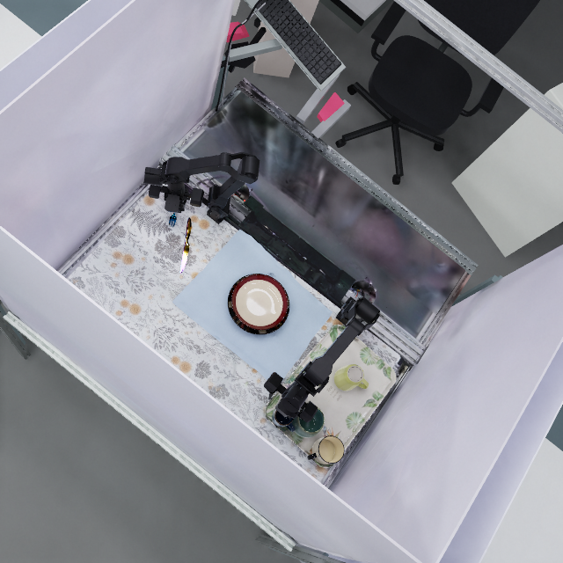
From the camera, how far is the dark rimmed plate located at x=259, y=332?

Approx. 221 cm.

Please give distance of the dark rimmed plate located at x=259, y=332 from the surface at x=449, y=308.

Approx. 78 cm.

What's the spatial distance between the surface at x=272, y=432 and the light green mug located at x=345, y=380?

Approx. 30 cm.

